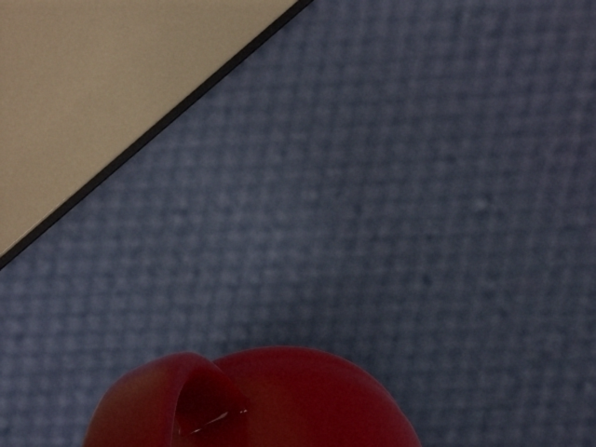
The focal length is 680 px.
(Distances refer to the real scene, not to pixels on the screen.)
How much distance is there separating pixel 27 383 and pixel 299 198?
0.287ft

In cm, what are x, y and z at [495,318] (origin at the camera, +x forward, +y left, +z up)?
(17.4, -5.1, -2.4)

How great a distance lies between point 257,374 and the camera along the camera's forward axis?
13.0 centimetres

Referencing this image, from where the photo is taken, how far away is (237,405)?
0.396ft

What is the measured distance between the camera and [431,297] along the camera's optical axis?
17.5cm

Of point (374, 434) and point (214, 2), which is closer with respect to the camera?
point (374, 434)

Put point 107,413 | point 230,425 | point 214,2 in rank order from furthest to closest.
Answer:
point 214,2, point 230,425, point 107,413

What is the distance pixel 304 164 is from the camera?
0.174 meters

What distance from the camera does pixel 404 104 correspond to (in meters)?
0.172

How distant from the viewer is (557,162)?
0.171 metres

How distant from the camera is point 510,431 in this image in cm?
17.6

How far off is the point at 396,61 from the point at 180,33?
0.055 metres

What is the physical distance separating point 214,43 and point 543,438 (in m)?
0.132

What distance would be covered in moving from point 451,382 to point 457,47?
86mm

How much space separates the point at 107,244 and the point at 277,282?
0.046m

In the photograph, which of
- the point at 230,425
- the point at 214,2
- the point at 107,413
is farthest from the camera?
the point at 214,2

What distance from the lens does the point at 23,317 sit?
0.179 meters

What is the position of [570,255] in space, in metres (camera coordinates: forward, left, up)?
(0.173, -0.070, -0.008)

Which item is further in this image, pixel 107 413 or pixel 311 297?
pixel 311 297

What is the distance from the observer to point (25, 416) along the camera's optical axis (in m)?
0.180

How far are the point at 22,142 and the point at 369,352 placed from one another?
0.104 m

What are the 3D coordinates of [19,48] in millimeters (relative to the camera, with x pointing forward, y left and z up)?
(171, 70, 44)

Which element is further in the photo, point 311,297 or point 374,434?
point 311,297
